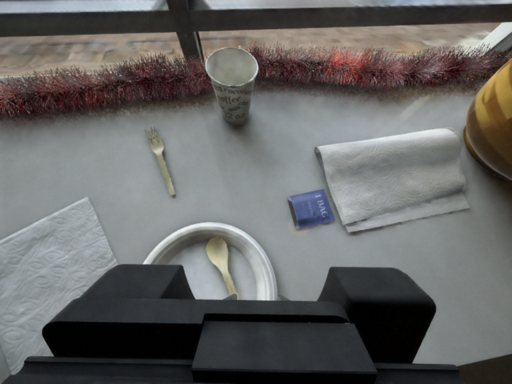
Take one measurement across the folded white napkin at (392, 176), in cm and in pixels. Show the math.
Real size ≈ 17.5 cm
Edge pixels: (386, 136), (400, 221)
Apparent size = √((400 − 386)² + (221 − 136)²) = 86 px
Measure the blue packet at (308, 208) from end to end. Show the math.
Real size ≈ 7.8 cm
Edge pixels: (291, 213), (329, 204)
Apparent size = √((329 − 291)² + (213 − 204)²) = 39 px
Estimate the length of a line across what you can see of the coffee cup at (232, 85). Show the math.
Real size ≈ 7.9 cm
Edge pixels: (214, 92), (255, 77)
Apparent size = √((255 − 214)² + (92 − 77)²) = 44 px
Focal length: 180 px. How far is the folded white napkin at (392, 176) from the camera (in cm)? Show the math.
Distance = focal length × real size / apparent size = 180 × 17.5 / 86 = 36.6 cm
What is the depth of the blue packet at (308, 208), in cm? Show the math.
Distance = focal length × real size / apparent size = 180 × 7.8 / 39 = 36.0 cm
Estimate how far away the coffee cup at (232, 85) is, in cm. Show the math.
Distance = focal length × real size / apparent size = 180 × 7.9 / 44 = 32.3 cm
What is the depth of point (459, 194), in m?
0.381
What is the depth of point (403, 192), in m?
0.366
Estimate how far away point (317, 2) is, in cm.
46.4
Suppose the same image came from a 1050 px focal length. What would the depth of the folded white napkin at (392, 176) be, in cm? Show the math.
Distance = focal length × real size / apparent size = 1050 × 17.5 / 86 = 213.7 cm
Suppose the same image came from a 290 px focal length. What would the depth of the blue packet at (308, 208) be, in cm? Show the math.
Distance = focal length × real size / apparent size = 290 × 7.8 / 39 = 58.0 cm
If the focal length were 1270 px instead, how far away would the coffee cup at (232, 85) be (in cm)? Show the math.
Distance = focal length × real size / apparent size = 1270 × 7.9 / 44 = 228.0 cm
